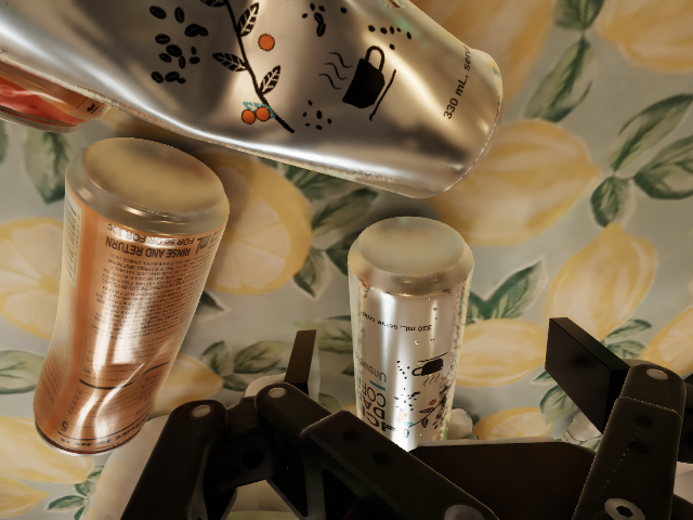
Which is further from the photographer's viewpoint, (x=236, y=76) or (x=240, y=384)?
(x=240, y=384)

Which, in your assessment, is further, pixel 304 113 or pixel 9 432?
pixel 9 432

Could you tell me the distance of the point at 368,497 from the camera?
0.245 feet

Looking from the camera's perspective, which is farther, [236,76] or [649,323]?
[649,323]

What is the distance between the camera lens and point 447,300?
0.172 meters

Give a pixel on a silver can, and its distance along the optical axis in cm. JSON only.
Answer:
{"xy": [405, 380], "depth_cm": 19.8}

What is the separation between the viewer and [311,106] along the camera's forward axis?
116 millimetres

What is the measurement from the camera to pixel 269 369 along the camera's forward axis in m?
0.266

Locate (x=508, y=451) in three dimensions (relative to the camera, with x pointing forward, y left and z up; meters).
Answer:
(0.089, -0.034, -0.041)

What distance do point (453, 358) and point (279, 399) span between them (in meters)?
0.116

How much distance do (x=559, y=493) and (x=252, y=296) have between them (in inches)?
7.04

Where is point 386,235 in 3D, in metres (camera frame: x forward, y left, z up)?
(0.200, -0.019, 0.012)

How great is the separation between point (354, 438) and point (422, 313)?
0.306ft

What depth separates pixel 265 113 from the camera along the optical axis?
11.6 cm

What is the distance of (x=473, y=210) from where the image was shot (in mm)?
212

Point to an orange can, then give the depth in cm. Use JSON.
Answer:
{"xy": [97, 347], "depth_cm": 16.6}

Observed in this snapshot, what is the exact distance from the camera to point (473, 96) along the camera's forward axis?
4.94 inches

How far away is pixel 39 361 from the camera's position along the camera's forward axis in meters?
0.240

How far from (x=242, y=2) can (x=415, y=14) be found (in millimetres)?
46
